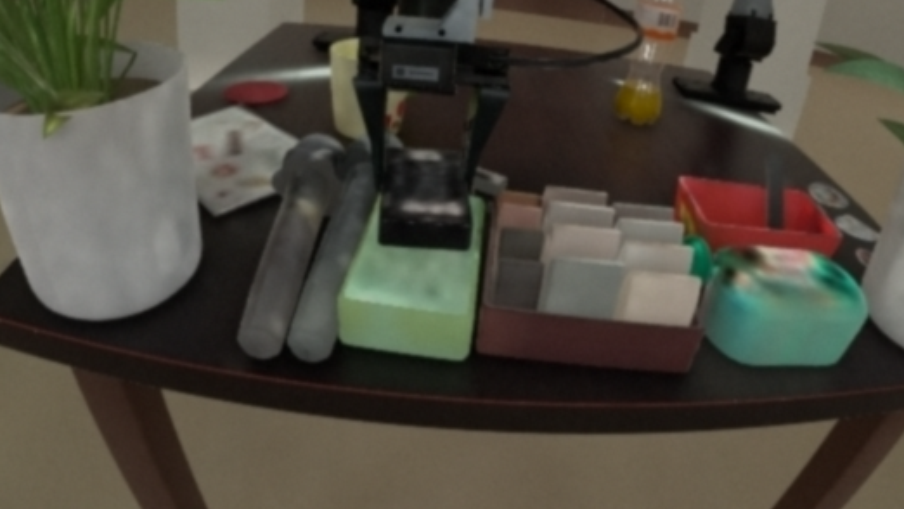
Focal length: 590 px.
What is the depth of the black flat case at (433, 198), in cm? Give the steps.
True span ~ 5.6 cm
Endpoints: (381, 196), (469, 201)
Span in the image = sqrt((469 - 381)**2 + (201 - 196)**2) = 88 px
Distance = focal length * true span / span in the image = 590 * 5.6 / 88 = 37.5 cm
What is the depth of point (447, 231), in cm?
35.1
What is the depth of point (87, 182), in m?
0.280
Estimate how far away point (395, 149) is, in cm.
43.0
